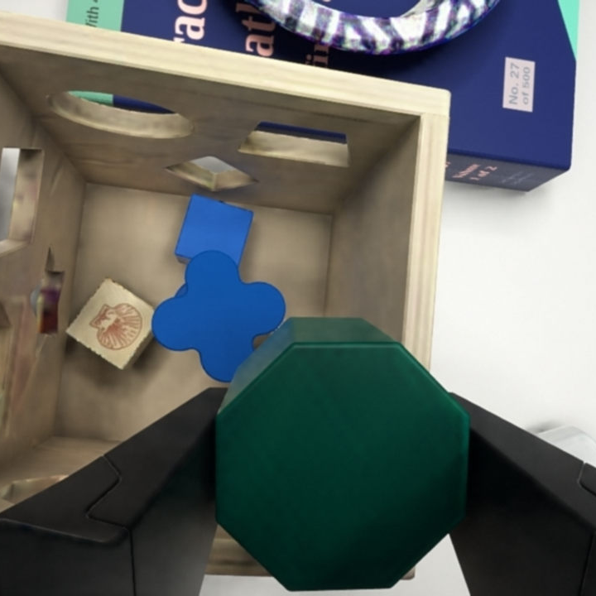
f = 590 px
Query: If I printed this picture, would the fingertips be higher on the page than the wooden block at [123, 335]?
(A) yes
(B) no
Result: B
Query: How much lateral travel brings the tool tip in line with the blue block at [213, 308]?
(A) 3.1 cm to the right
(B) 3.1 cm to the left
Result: B
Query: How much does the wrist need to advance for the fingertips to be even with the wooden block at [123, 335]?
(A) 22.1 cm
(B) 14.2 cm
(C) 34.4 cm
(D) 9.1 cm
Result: B
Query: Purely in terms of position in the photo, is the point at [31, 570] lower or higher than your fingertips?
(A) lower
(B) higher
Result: A
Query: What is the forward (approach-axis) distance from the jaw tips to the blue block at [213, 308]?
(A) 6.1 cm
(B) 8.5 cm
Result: B
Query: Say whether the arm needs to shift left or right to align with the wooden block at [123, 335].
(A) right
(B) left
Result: B
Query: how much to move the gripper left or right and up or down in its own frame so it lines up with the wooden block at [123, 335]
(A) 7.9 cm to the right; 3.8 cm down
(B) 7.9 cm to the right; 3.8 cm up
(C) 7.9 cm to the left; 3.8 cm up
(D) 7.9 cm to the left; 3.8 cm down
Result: D
